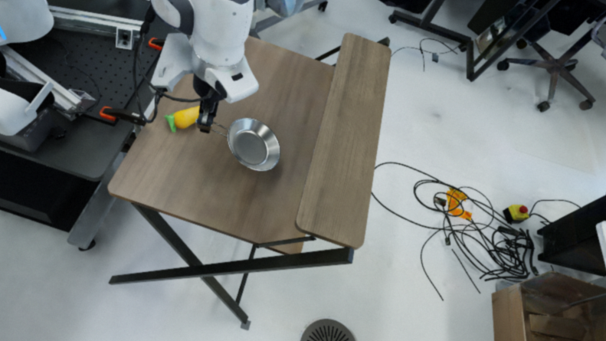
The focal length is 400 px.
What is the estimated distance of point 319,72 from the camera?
46.93 inches

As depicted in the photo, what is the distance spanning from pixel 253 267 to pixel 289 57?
63.4 centimetres

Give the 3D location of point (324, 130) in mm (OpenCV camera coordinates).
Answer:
(47, -90, 904)

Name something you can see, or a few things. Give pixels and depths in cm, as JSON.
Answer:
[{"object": "yellow-orange carrot", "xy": [186, 116], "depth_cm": 93.4}, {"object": "silver metal pan", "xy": [264, 152], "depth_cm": 94.4}]

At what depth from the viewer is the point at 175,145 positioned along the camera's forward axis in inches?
36.50

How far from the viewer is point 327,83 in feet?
3.855

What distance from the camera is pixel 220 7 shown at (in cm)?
56.7

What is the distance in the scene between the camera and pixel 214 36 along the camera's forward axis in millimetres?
605

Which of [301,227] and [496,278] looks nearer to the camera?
[301,227]

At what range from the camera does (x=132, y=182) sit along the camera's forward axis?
2.787 feet

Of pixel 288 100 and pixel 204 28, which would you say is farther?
pixel 288 100

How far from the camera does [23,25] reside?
0.857 meters

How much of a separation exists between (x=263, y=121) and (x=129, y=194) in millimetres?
384

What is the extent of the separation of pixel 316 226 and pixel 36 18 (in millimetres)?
786

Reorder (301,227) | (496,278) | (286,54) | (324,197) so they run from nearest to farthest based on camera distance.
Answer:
(301,227)
(324,197)
(286,54)
(496,278)

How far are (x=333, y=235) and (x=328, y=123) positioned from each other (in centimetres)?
27.7

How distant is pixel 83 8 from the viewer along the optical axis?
3.529 ft

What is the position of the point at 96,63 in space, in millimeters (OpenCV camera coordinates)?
(-522, -271, 972)
